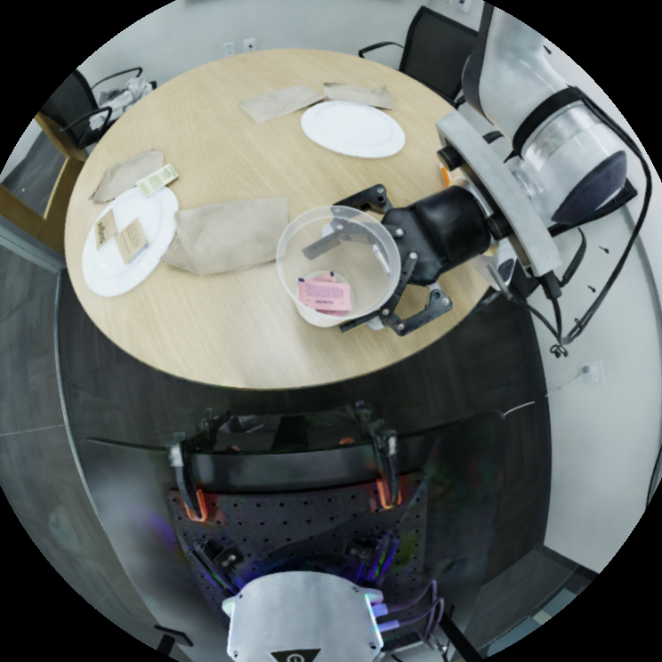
Please report the distance between the lens and the white plate at (353, 130).
(A) 0.32 m
(B) 0.17 m
A
Find the distance between the grey-beige napkin at (198, 246) and the camera.
(A) 0.17 m
(B) 0.27 m
B
Camera distance of the point at (351, 586)?
(A) 0.36 m
(B) 0.17 m
(C) 0.08 m
(D) 0.03 m
B
